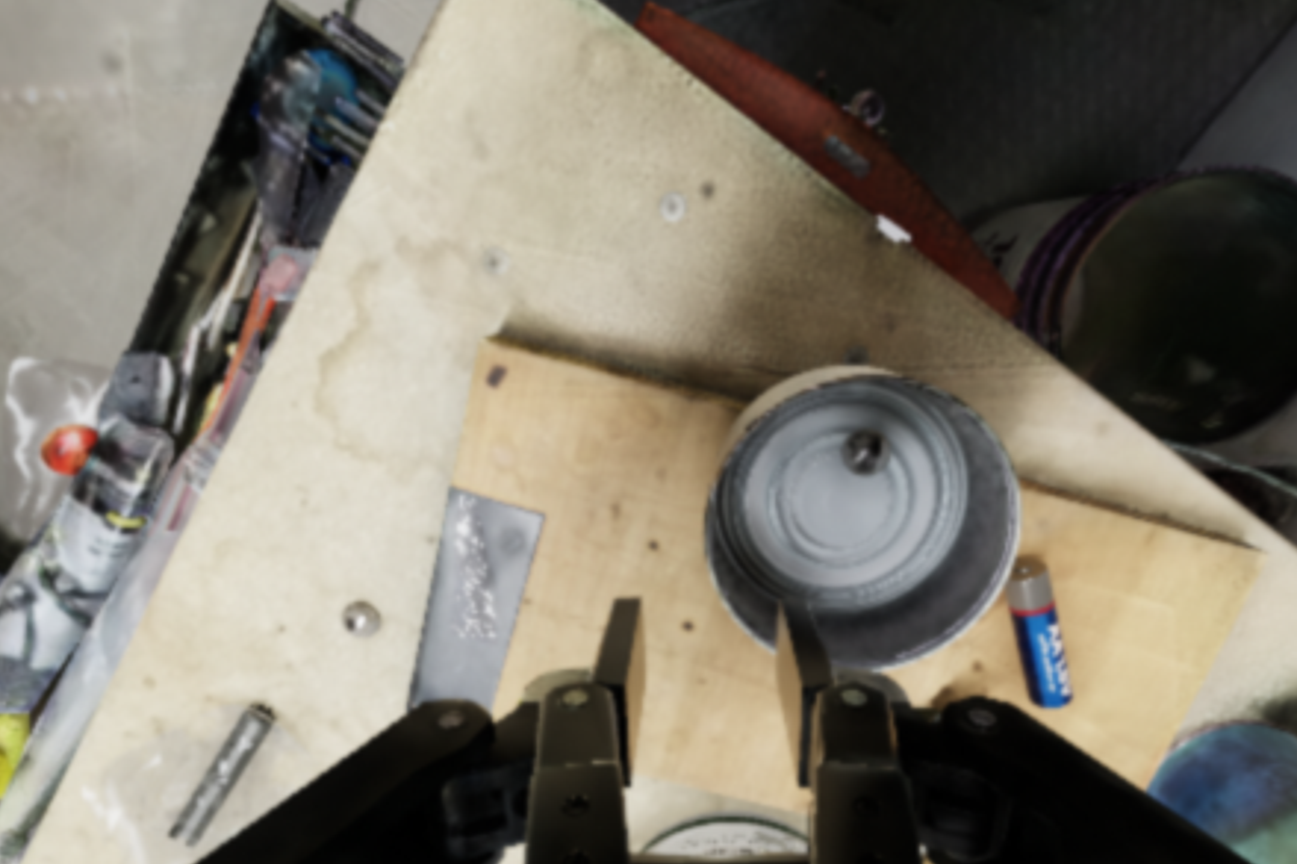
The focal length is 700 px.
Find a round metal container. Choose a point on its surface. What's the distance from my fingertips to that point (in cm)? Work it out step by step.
Where the fingertips would meet: at (710, 637), depth ~ 16.0 cm
Round metal container: at (797, 511), depth ~ 22.1 cm
Ahead = object depth - fingertip depth = 22.1 - 16.0 = 6.1 cm
Right of the fingertips ~ 2.8 cm
Down from the fingertips ~ -2.8 cm
Straight-line distance = sqrt(ahead**2 + right**2 + down**2) = sqrt(6.1**2 + 2.8**2 + (-2.8)**2) = 7.3 cm
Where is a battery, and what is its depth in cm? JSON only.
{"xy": [1030, 591], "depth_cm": 21.8}
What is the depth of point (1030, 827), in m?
0.106
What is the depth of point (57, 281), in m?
1.108
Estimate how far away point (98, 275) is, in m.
1.105
